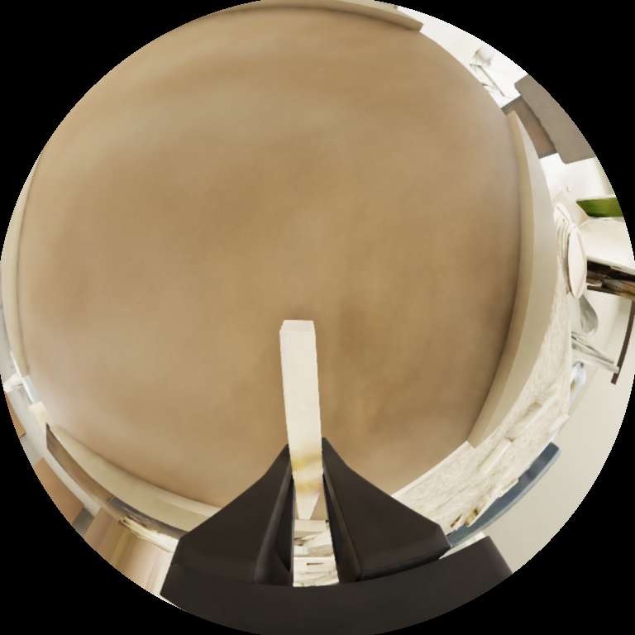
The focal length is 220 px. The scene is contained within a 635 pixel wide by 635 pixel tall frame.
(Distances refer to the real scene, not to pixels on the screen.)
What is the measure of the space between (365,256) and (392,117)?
95 millimetres

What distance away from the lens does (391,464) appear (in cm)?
13.5

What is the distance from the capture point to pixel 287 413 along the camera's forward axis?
0.074 m

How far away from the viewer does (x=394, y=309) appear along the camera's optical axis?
0.368 ft

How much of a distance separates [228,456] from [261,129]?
0.205 metres

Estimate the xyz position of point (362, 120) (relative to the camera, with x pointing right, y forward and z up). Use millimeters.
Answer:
(26, 91, 114)

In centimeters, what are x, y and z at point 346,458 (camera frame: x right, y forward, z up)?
(1.9, 13.0, -9.6)

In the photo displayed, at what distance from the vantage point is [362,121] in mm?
91

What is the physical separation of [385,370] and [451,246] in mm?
81

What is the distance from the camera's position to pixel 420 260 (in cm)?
10.8

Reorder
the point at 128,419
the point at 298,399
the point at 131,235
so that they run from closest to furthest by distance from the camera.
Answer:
the point at 298,399 → the point at 131,235 → the point at 128,419

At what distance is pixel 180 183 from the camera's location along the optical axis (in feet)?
0.300

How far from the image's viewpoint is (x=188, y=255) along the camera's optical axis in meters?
0.100

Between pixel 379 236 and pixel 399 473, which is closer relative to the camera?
pixel 379 236

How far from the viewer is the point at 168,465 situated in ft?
0.409

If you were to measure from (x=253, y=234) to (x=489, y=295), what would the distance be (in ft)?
0.486

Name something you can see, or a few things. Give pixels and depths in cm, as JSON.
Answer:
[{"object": "thin wooden strip", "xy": [307, 435], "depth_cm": 7.7}]

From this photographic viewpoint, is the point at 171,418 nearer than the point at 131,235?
No
